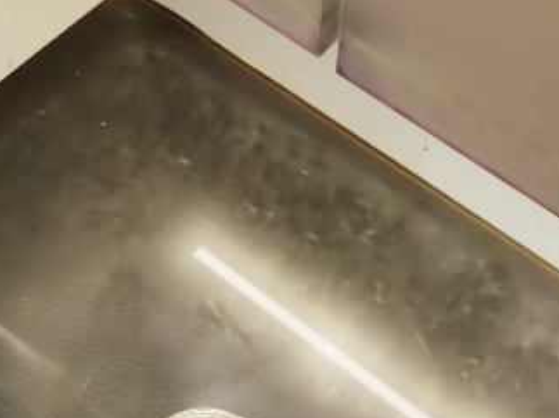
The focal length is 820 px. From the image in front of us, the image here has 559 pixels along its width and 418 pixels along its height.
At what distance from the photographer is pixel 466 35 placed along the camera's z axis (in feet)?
0.452

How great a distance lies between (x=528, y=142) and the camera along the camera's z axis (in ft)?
0.486

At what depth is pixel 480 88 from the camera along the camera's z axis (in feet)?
0.480

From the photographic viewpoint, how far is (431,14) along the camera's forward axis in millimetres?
140

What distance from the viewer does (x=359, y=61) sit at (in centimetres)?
16.7

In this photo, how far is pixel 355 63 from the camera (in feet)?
0.551

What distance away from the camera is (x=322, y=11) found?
0.535 feet
